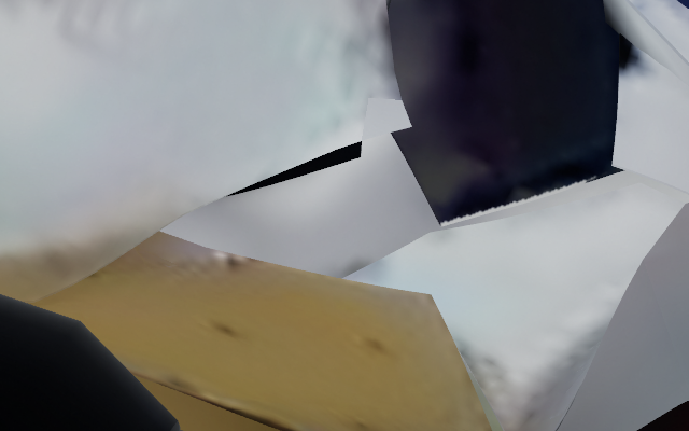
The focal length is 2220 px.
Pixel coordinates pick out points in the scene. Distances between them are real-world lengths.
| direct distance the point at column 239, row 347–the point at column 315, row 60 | 9.0 cm |
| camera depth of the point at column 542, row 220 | 59.2 cm |
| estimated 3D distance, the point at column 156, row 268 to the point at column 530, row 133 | 12.0 cm |
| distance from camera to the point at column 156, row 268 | 53.5 cm |
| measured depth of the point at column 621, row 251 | 58.8 cm |
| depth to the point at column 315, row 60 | 56.4 cm |
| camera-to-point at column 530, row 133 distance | 60.0 cm |
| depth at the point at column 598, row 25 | 61.8 cm |
